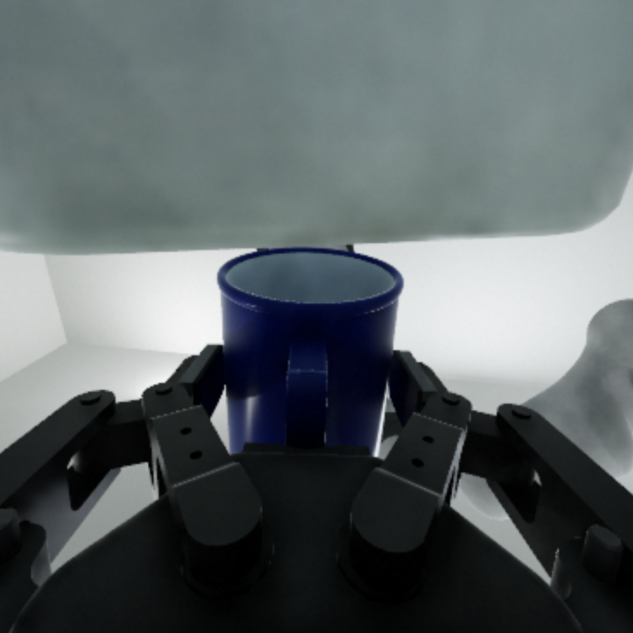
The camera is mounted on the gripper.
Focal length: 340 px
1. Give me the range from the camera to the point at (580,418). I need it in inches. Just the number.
16.0
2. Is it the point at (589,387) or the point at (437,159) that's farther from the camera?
point at (589,387)
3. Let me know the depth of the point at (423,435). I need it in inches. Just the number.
3.3
